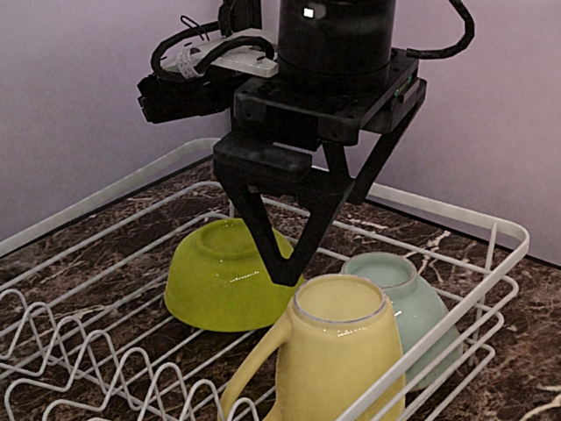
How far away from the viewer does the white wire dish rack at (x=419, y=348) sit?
54.7 cm.
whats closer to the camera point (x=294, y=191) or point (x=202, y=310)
Point (x=294, y=191).
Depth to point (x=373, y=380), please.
55.5 cm.
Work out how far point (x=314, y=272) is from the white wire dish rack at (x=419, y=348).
30.2 cm.
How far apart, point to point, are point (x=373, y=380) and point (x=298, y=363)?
4.4 cm.
